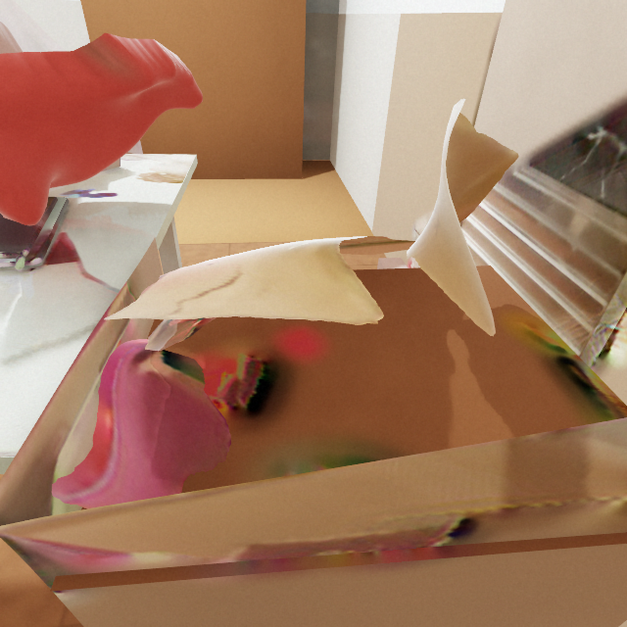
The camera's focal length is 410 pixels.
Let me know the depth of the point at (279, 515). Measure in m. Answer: 0.244 metres.
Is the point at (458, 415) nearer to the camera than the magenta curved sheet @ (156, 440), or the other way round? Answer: The magenta curved sheet @ (156, 440).
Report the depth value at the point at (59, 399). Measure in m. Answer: 0.310 metres.
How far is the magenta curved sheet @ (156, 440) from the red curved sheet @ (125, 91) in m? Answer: 0.444 metres.
